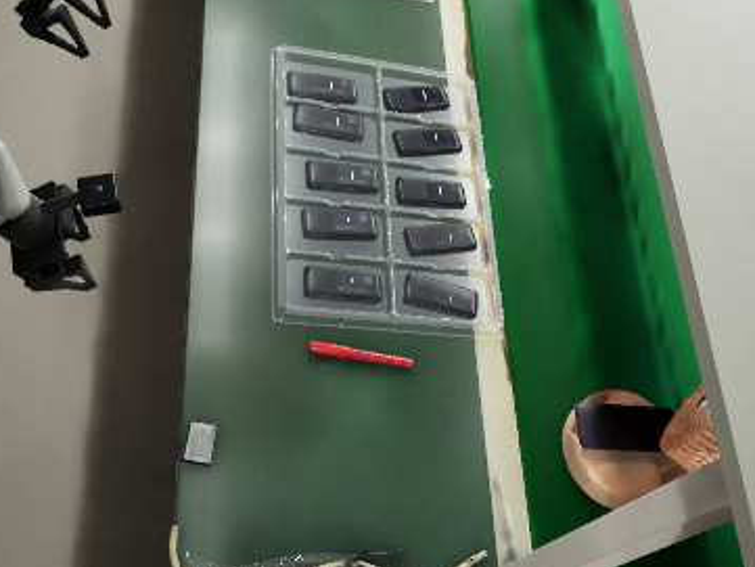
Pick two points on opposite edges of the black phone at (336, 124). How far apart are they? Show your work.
Physical size ≈ 10.7 cm
Opposite edges: (293, 117), (363, 129)
Size in the image = √((363 − 293)² + (129 − 117)²) = 71 px
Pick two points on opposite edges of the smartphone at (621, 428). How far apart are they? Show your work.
Physical size ≈ 6.6 cm
Opposite edges: (621, 450), (623, 403)
Size in the image = √((623 − 621)² + (450 − 403)²) = 47 px
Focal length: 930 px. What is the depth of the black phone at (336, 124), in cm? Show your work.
Depth = focal length × physical size ÷ size in the image = 930 × 10.7 ÷ 71 = 140.2 cm
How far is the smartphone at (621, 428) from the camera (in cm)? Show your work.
Depth = focal length × physical size ÷ size in the image = 930 × 6.6 ÷ 47 = 130.6 cm
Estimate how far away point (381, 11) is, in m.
1.538
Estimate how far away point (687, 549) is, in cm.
123.9
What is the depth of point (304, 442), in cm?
114.8
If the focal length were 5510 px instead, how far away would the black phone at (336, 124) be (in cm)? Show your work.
Depth = focal length × physical size ÷ size in the image = 5510 × 10.7 ÷ 71 = 830.4 cm
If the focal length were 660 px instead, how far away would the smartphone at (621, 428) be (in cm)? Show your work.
Depth = focal length × physical size ÷ size in the image = 660 × 6.6 ÷ 47 = 92.7 cm
